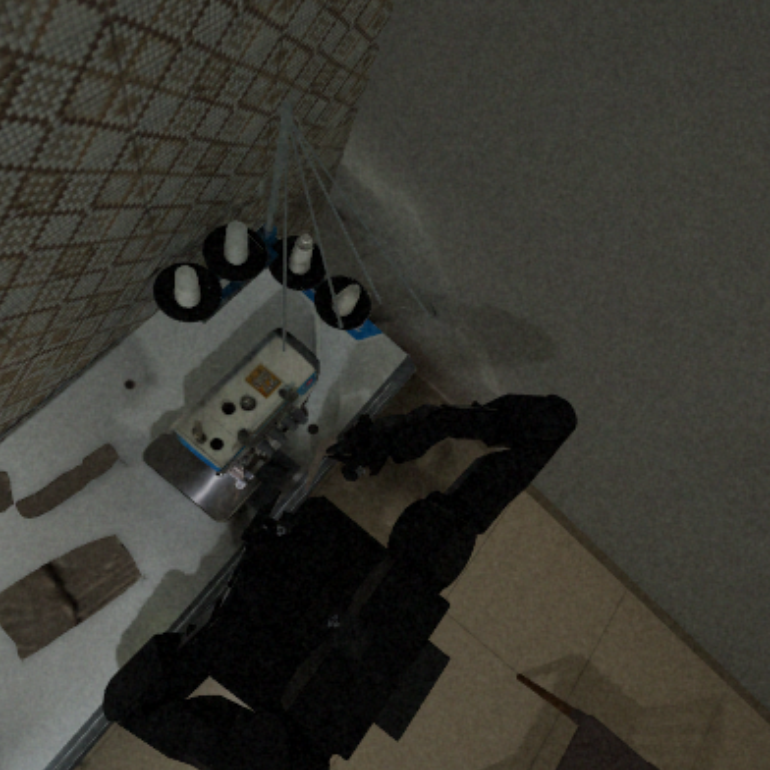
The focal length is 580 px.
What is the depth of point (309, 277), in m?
1.318
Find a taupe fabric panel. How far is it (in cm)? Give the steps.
Position in the image: (46, 602)
Endpoints: (44, 564), (82, 622)
Apparent size = √((82 − 44)² + (622 − 564)²) = 69 px
Real size ≈ 13.8 cm
Depth = focal length × real size / apparent size = 580 × 13.8 / 69 = 116.0 cm
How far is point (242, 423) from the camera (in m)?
1.111
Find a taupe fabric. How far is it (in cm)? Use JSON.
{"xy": [40, 501], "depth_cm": 116.9}
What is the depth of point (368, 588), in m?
0.928
